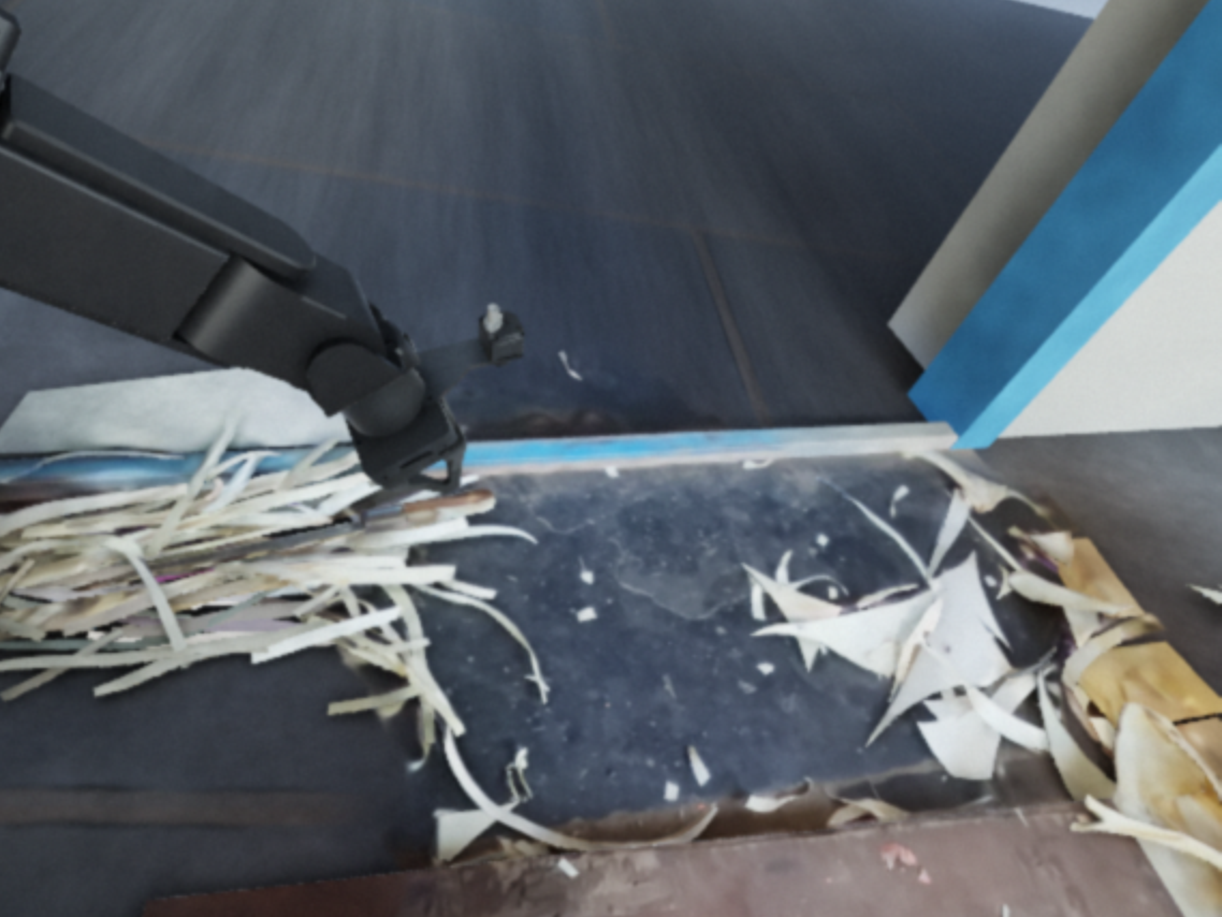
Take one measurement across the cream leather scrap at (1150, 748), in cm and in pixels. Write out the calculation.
True size ≈ 8.1 cm
Opposite edges: (1141, 704), (1162, 800)
Size in the image = √((1162 − 1141)² + (800 − 704)²) = 98 px
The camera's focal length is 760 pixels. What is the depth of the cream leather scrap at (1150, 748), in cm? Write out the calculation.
Distance = focal length × true size / size in the image = 760 × 8.1 / 98 = 62.8 cm
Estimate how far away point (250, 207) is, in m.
0.40
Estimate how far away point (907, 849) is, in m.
0.55
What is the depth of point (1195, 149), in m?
0.65
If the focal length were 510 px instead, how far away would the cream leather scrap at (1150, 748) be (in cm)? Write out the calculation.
Distance = focal length × true size / size in the image = 510 × 8.1 / 98 = 42.2 cm
